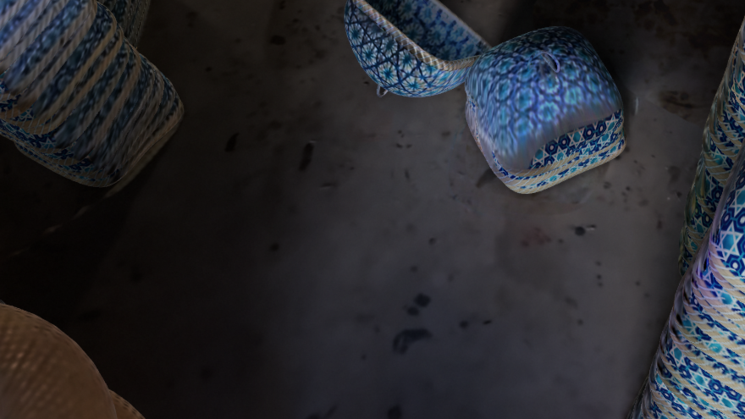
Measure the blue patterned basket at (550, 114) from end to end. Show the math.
Real size ≈ 20.4 cm
Opposite edges: (514, 38), (574, 158)
Size in pixels = √((574 - 514)² + (158 - 38)²) = 134 px
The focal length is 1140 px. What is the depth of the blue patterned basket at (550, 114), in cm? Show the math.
Depth = focal length × real size / size in pixels = 1140 × 20.4 / 134 = 173.6 cm
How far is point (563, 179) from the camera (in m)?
1.77
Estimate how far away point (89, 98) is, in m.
1.61
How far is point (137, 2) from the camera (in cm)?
194.3
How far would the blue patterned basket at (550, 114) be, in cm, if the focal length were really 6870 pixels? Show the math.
Depth = focal length × real size / size in pixels = 6870 × 20.4 / 134 = 1045.9 cm
